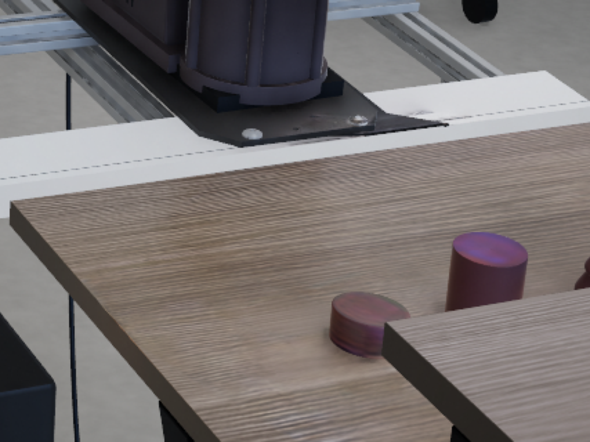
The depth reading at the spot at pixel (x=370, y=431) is 1.12 m.
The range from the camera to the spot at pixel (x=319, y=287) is 1.25 m.
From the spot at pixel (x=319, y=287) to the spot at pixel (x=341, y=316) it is 0.07 m.
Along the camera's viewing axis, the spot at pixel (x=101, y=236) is 1.28 m out.
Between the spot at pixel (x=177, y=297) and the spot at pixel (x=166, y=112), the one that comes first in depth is the spot at pixel (x=177, y=297).
